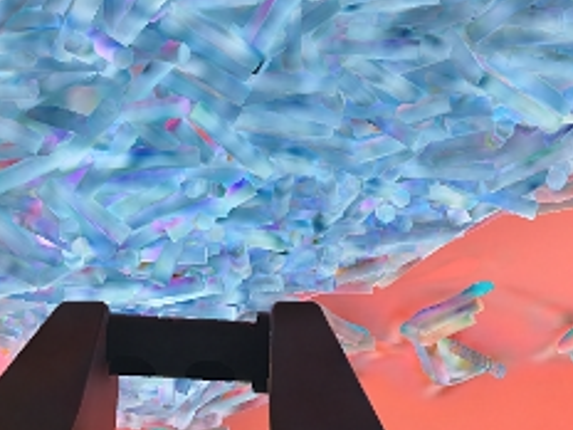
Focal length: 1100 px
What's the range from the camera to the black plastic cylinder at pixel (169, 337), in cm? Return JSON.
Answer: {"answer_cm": 9}
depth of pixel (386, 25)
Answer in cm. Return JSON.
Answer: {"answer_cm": 13}
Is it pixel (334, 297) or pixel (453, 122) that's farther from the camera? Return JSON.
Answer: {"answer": "pixel (334, 297)"}
